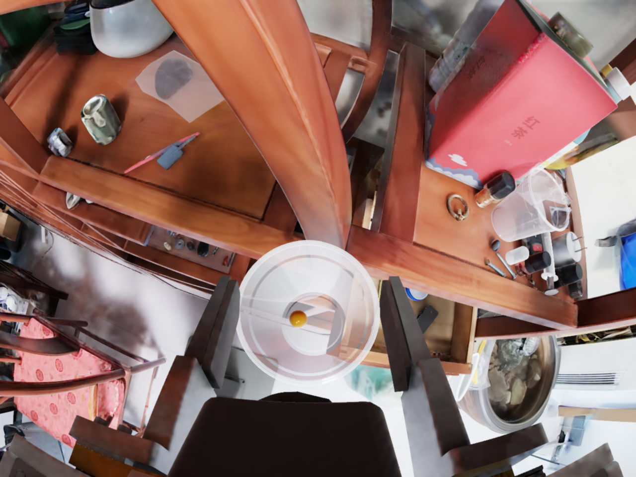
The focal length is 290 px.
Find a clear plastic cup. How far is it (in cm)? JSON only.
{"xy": [327, 342], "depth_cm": 16.9}
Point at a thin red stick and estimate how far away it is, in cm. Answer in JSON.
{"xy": [147, 159], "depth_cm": 26.1}
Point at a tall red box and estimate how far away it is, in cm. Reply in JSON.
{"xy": [500, 119], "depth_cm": 17.7}
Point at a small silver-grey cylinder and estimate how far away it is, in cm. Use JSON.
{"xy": [61, 144], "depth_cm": 22.6}
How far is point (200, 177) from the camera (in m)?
0.271
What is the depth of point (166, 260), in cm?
58.3
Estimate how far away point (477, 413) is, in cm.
92.5
